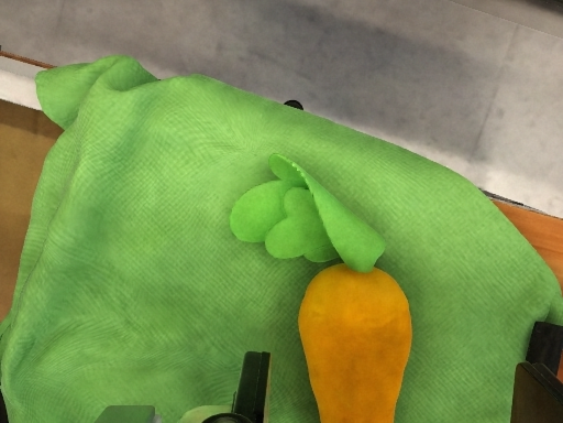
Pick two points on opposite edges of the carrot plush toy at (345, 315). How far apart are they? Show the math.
Real size ≈ 10.9 cm
Edges: (270, 155), (393, 418)
Size in pixels = √((393 − 270)² + (418 − 155)²) = 290 px
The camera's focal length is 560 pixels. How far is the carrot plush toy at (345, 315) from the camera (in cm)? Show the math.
Distance = focal length × real size / size in pixels = 560 × 10.9 / 290 = 21.0 cm
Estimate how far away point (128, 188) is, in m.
0.226
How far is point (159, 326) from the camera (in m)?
0.233
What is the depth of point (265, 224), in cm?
22.3
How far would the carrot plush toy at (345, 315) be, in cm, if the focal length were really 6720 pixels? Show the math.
Distance = focal length × real size / size in pixels = 6720 × 10.9 / 290 = 252.6 cm
